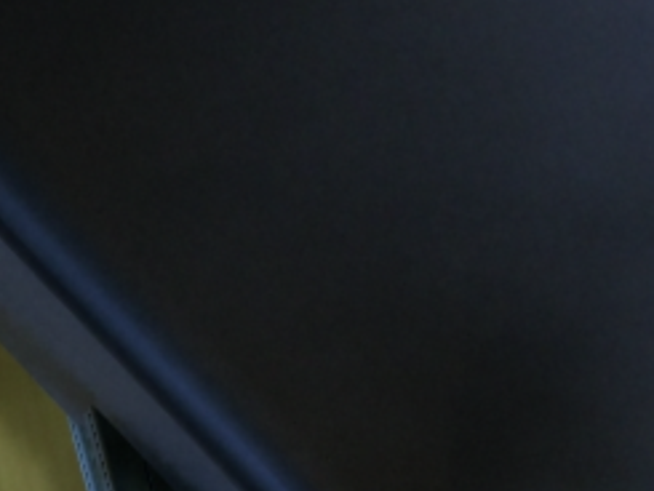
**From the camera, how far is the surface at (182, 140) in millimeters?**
787 millimetres

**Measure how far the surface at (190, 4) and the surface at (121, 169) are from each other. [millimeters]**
34 millimetres

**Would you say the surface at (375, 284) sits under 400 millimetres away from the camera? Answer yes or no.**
no

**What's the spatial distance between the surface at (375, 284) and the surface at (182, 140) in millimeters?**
44 millimetres

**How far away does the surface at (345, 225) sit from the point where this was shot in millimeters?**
785 millimetres

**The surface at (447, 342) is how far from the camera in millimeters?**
781 millimetres

